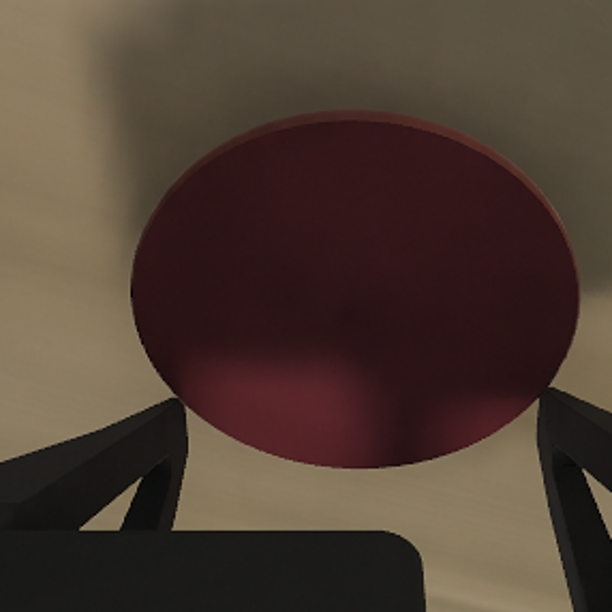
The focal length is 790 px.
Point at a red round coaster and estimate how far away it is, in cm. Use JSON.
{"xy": [386, 270], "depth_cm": 15.2}
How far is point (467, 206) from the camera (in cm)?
14.4
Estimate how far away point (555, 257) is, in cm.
15.1
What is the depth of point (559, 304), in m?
0.157
